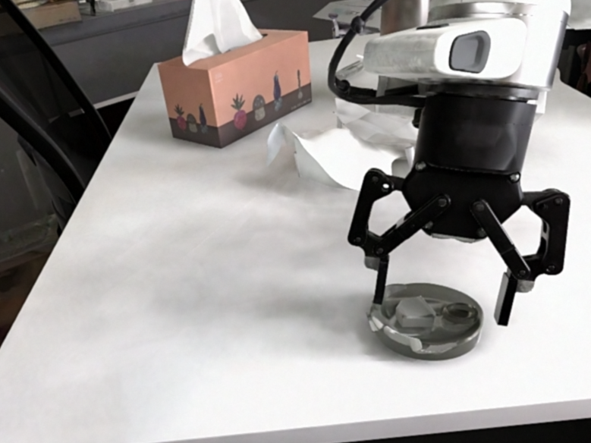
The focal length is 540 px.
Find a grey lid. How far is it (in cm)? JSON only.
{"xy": [450, 322], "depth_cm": 42.9}
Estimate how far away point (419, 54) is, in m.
0.311
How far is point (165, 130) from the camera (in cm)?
93.9
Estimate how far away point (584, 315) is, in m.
0.434
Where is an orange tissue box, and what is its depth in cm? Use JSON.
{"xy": [207, 109], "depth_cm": 80.6}
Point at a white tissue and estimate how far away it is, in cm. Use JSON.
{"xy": [224, 10], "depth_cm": 83.5}
